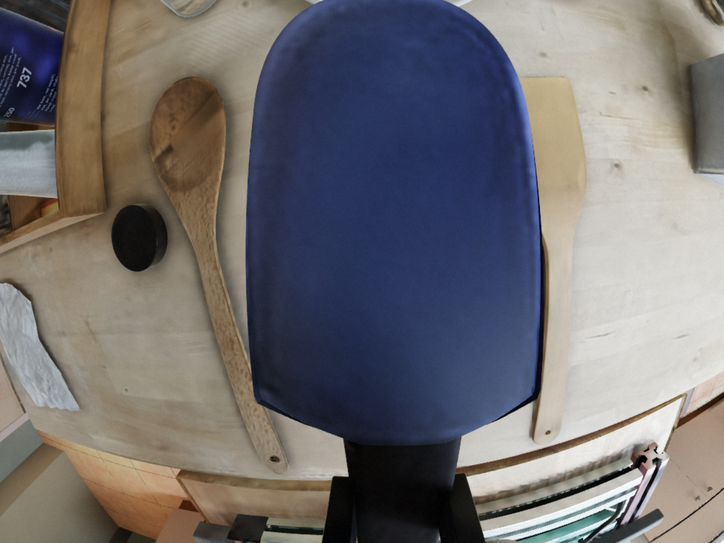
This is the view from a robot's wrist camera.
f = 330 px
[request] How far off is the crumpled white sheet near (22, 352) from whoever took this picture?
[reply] about 252 millimeters
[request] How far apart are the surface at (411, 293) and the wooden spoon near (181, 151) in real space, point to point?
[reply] about 208 millimeters
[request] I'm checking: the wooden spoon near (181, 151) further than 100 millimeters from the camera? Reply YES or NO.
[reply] YES
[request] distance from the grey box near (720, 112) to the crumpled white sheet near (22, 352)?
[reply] about 790 millimeters
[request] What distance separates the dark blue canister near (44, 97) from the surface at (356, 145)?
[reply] about 288 millimeters
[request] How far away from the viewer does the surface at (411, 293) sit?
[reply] about 69 millimeters
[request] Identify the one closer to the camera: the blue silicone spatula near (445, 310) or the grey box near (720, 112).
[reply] the blue silicone spatula
